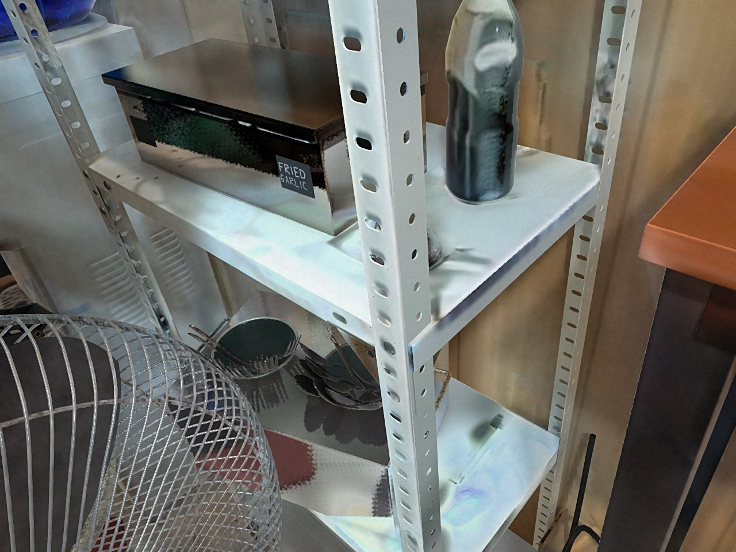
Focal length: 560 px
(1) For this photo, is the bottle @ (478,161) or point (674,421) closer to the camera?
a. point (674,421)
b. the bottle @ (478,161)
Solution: a
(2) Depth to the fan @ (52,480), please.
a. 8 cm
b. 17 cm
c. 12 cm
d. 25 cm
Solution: d
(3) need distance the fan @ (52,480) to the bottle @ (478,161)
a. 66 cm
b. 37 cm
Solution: b
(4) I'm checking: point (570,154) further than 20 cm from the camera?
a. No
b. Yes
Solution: b
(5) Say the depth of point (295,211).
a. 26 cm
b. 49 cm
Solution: b
